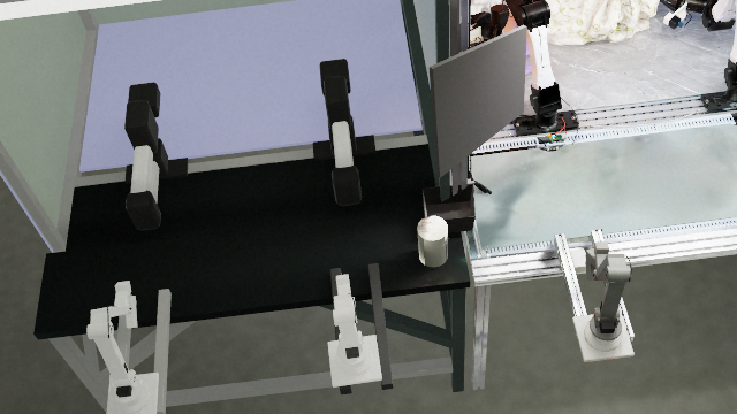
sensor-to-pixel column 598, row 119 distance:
2.83m
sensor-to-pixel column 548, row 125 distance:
2.78m
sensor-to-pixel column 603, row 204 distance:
2.62m
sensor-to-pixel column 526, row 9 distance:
2.60m
